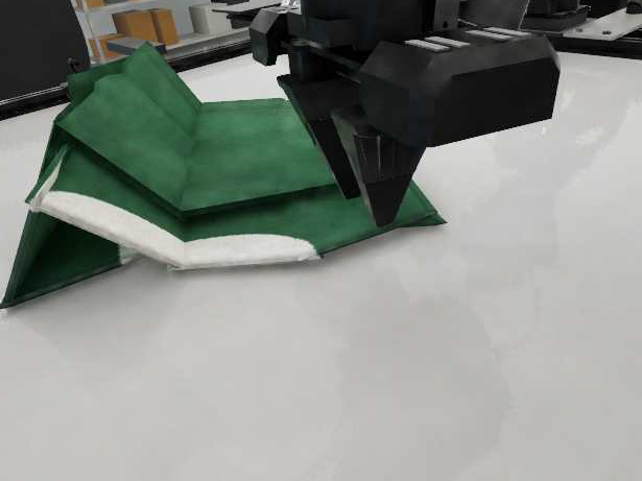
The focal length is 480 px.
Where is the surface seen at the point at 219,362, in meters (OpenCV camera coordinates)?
(-0.044, 0.053, 0.209)

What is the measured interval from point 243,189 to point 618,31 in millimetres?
482

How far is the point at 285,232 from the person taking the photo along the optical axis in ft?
0.92

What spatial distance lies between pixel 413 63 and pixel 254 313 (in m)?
0.14

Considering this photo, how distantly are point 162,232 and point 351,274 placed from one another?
0.11m

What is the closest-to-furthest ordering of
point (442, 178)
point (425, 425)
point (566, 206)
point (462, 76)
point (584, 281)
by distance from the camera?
point (462, 76), point (425, 425), point (584, 281), point (566, 206), point (442, 178)

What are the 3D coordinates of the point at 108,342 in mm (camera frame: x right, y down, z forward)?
(-100, 48, 228)

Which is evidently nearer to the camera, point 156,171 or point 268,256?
point 268,256

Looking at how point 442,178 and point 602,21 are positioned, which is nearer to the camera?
point 442,178

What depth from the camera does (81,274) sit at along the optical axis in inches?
10.59

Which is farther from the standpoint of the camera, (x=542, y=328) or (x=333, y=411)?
(x=542, y=328)

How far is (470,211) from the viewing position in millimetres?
291

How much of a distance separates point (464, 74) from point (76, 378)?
19.7 cm

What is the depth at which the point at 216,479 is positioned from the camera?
0.539ft

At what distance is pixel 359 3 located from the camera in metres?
0.19

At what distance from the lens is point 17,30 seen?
1.38 meters

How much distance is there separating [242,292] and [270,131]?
0.21m

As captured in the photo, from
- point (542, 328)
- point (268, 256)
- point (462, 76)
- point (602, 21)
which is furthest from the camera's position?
point (602, 21)

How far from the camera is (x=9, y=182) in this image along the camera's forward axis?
40.7 cm

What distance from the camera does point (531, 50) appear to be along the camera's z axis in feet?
0.51

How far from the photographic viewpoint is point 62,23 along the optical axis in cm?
144.1

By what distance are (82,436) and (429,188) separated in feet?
0.78

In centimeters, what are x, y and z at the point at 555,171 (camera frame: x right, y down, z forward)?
(15.7, -4.6, 32.1)
